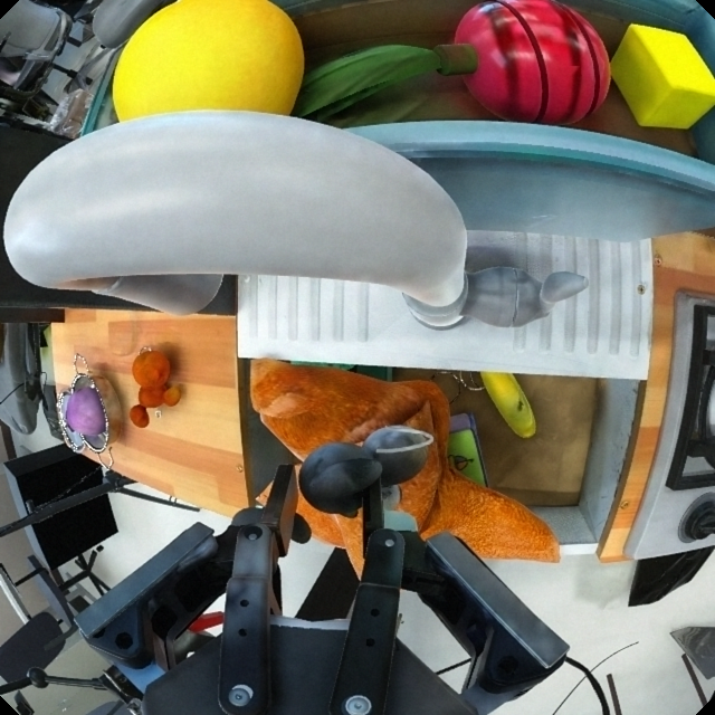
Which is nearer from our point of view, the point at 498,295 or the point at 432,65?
the point at 432,65

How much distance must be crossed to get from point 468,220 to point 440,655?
1396 mm

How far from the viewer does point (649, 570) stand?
574 millimetres

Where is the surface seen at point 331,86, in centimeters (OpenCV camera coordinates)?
(-0.8, -8.7, 8.5)

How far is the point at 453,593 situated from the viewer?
9.0 cm

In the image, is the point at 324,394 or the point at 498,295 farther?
the point at 324,394

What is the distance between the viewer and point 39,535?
0.865 metres

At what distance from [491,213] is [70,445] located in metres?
0.603

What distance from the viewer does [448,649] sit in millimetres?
868

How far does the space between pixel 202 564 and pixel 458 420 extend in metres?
0.238

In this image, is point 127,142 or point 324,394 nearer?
point 127,142

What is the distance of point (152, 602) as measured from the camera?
6.9 centimetres

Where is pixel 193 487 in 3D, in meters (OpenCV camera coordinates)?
(-0.171, 0.136, 0.309)

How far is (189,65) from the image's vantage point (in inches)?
2.22

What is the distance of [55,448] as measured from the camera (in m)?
1.147

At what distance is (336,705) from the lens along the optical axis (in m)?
0.045

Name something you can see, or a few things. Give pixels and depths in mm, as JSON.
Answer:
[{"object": "gray plush toy", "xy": [340, 468], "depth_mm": 122}, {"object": "yellow cube", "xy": [651, 113], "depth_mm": 62}, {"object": "small pot", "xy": [97, 445], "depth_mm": 330}, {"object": "yellow toy", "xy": [507, 388], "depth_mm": 274}, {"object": "light stand", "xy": [114, 486], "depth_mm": 625}, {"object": "grey faucet spout", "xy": [178, 237], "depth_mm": 27}]

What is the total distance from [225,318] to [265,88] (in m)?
0.222
